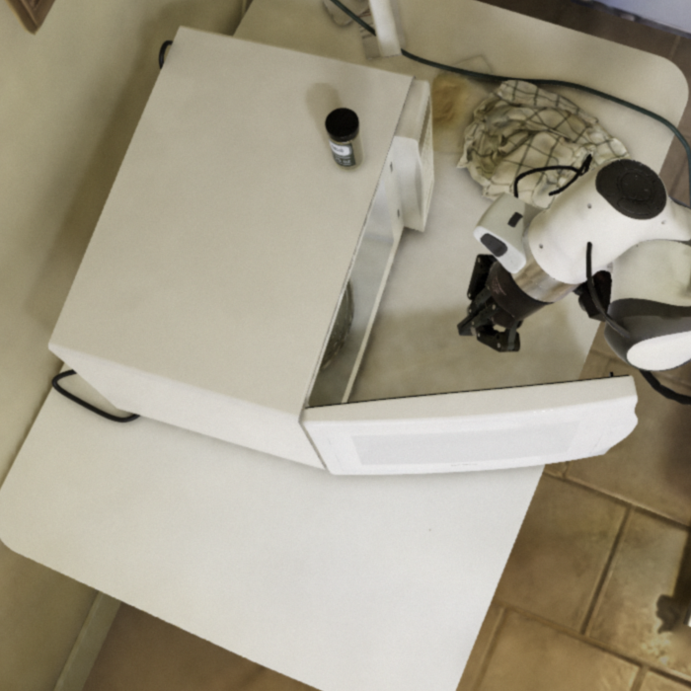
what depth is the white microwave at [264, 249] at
about 140 centimeters
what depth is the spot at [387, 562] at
about 154 centimeters
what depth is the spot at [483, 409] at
about 129 centimeters
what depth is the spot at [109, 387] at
about 152 centimeters
